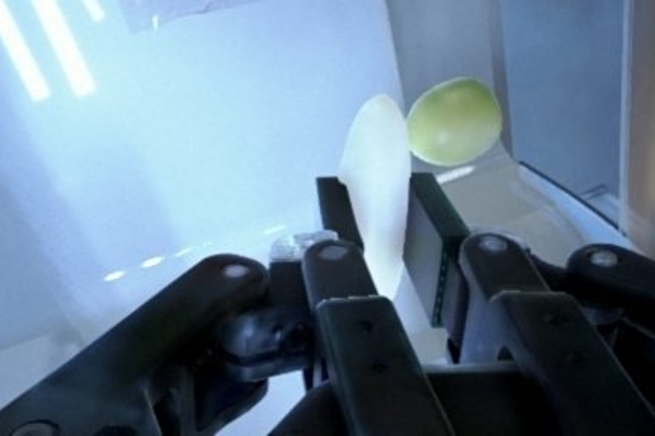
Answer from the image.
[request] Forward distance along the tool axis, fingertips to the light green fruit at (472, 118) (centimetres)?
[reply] ~13.1 cm
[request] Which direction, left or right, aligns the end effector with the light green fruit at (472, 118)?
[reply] Right
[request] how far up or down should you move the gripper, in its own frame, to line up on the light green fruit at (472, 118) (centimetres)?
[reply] Down by 1.7 cm
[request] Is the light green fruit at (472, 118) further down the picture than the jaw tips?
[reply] No
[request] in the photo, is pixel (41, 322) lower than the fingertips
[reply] Yes
